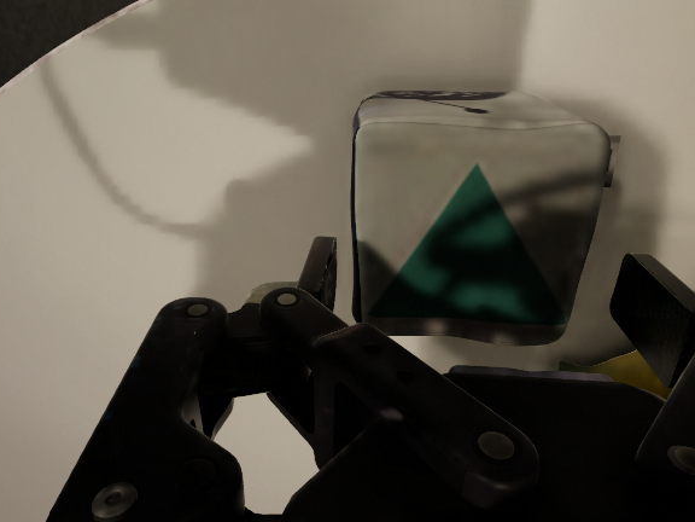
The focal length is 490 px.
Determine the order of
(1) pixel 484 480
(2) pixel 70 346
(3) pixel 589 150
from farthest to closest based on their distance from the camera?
(2) pixel 70 346, (3) pixel 589 150, (1) pixel 484 480

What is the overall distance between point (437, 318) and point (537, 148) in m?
0.07

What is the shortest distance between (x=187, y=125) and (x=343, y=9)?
0.287 ft

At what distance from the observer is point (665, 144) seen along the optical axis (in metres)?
0.22

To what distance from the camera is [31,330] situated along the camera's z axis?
11.41 inches

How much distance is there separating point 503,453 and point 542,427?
0.056 ft

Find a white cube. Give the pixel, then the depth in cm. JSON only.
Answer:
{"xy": [495, 251], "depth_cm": 16.3}

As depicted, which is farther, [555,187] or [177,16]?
[177,16]

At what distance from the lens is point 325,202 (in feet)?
0.80

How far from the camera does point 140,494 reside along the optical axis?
0.07m

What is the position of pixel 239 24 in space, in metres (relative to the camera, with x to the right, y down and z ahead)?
(-0.046, -0.100, 0.210)

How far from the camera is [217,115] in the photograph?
0.23 meters

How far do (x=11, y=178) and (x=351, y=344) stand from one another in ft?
0.79

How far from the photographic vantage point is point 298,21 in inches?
8.20

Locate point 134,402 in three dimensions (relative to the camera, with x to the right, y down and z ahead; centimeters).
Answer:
(-3.4, 2.3, 7.9)

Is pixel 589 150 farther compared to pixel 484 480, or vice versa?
pixel 589 150

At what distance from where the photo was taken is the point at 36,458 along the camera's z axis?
0.34 meters

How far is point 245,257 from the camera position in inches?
10.23
